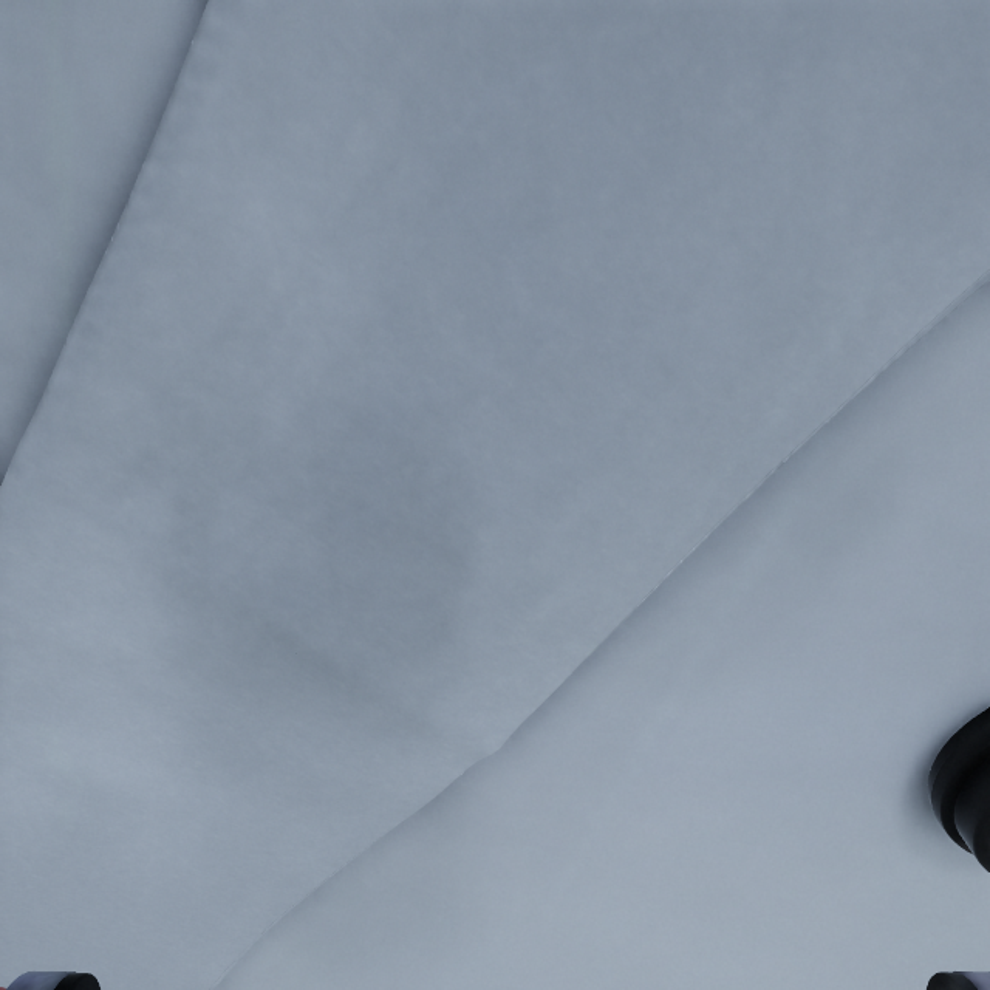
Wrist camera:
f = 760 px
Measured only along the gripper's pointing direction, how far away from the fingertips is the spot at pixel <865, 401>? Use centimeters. Still 8 centimeters.
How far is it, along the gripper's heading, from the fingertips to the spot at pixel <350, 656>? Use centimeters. Approximately 9 centimeters.
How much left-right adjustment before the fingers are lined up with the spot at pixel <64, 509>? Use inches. Something like 4 inches left.
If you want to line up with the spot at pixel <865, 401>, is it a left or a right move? Right, no doubt.
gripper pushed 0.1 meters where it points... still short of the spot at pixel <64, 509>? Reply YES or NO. NO
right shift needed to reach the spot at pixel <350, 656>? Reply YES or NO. NO
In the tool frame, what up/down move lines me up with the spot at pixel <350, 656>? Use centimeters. It's 2 centimeters down in the gripper's frame.
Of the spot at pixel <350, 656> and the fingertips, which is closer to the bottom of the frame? The fingertips are nearer the bottom of the frame than the spot at pixel <350, 656>.
